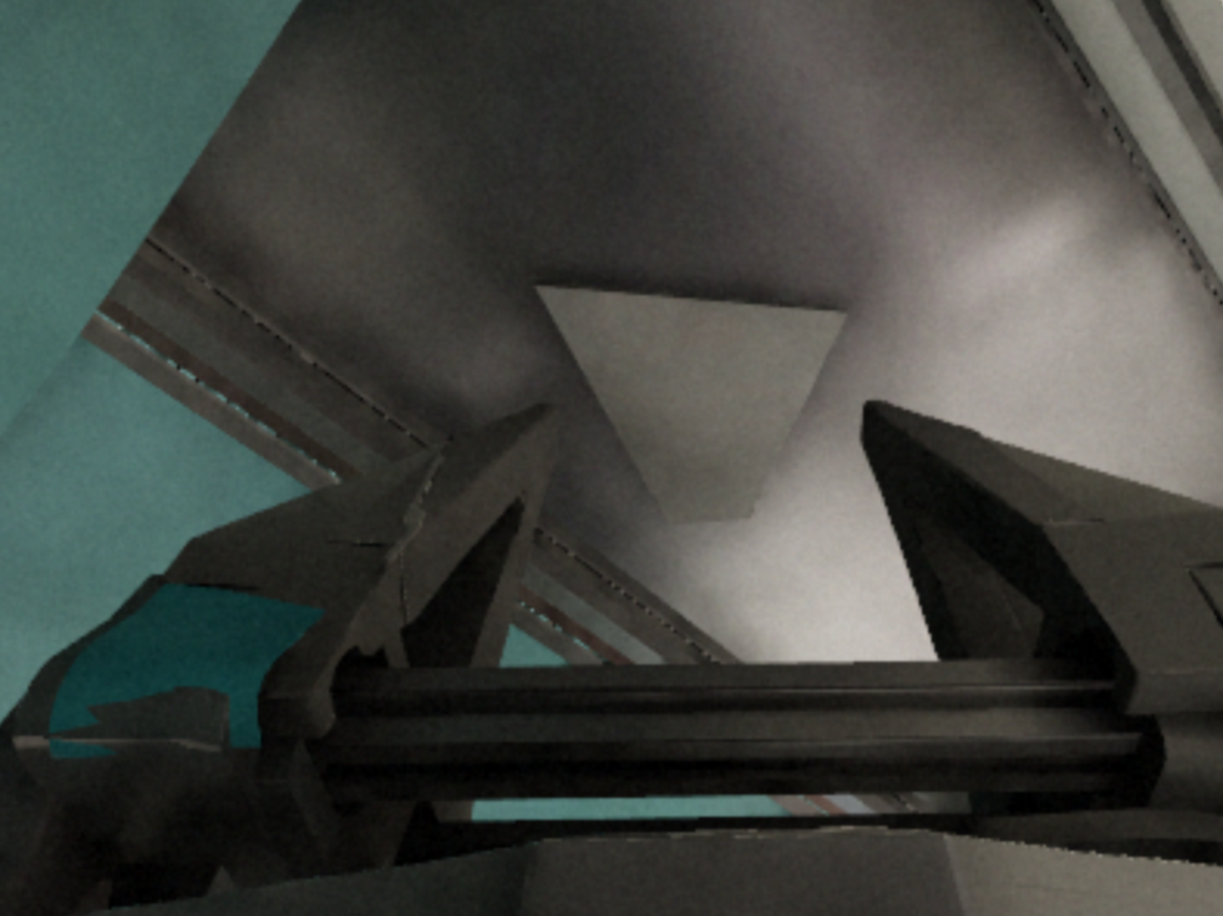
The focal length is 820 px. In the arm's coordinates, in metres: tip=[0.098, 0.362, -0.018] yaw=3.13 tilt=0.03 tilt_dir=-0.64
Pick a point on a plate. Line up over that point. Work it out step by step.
Plate: pixel (690, 430)
Where the gripper would land: (710, 374)
Offset right in the image ≈ -0.005 m
Offset up in the image ≈ -0.015 m
Image right, in the arm's axes = (cos(yaw), sin(yaw)) = (cos(3.13), sin(3.13)) = (-1.000, 0.012)
Image up, in the arm's axes = (-sin(yaw), cos(yaw)) = (-0.012, -1.000)
Move = offset right · image right + offset up · image up = -0.005 · (-1.000, 0.012) + (-0.015) · (-0.012, -1.000) = (0.005, 0.015) m
Target = tip + move = (0.098, 0.362) + (0.005, 0.015) = (0.103, 0.377) m
Distance to move = √(0.005² + 0.015²) = 0.016 m
Lined up to begin with (within 0.02 m)? 0.016 < 0.02, so yes
